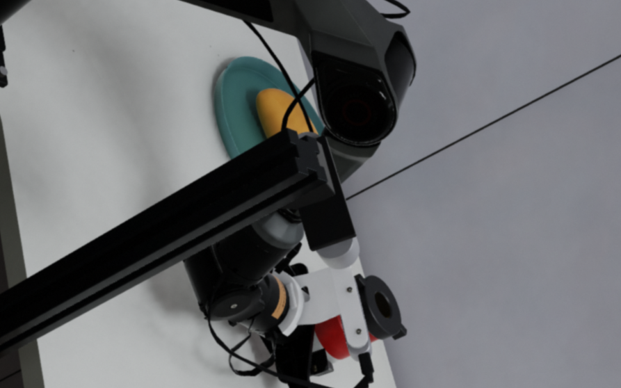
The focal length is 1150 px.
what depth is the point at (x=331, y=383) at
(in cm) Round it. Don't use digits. One hundred thirty centimetres
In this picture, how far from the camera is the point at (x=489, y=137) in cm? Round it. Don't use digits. One hundred forty-one centimetres
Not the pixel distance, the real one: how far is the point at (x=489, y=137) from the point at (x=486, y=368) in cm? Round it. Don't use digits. Twenty-eight centimetres
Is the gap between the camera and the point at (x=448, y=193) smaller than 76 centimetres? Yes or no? No
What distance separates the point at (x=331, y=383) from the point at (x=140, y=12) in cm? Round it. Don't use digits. Forty-eight centimetres
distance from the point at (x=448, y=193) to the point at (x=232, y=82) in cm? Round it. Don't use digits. Thirty centimetres
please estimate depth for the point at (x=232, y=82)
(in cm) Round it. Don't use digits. One hundred forty-one centimetres
